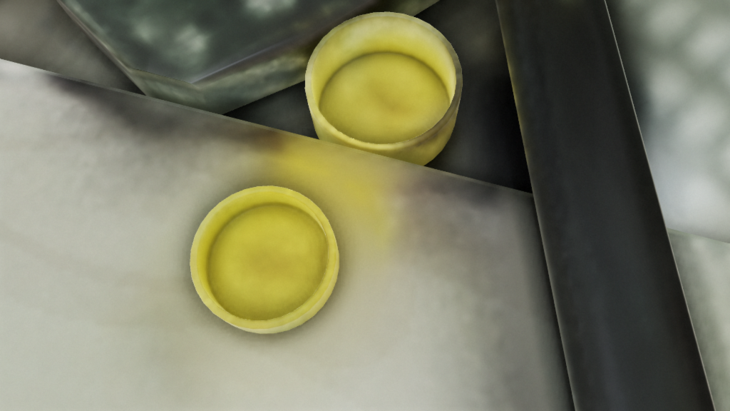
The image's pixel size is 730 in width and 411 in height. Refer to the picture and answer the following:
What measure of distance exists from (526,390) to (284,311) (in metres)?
0.047

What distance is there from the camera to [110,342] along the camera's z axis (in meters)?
0.117

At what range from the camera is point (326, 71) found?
14.8 centimetres

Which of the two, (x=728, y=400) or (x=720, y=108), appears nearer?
(x=728, y=400)

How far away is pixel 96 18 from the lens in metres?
0.138

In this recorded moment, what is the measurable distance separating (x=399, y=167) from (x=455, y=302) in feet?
0.099

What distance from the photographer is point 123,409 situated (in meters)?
0.113

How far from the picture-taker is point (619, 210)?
0.358 feet

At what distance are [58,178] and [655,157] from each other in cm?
13.4

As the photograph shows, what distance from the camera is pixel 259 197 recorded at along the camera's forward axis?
4.71 inches

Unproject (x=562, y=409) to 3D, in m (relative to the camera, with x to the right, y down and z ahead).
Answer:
(0.036, 0.037, 0.110)

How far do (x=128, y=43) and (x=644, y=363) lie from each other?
0.123 m

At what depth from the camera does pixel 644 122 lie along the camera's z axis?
0.147 m

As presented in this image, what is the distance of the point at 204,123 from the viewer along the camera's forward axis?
0.132 meters

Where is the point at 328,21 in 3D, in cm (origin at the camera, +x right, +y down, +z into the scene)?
(-0.8, -4.2, 14.0)

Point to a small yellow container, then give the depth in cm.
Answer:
(364,63), 15.3 cm

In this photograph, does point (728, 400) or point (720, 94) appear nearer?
point (728, 400)

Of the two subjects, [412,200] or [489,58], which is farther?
[489,58]
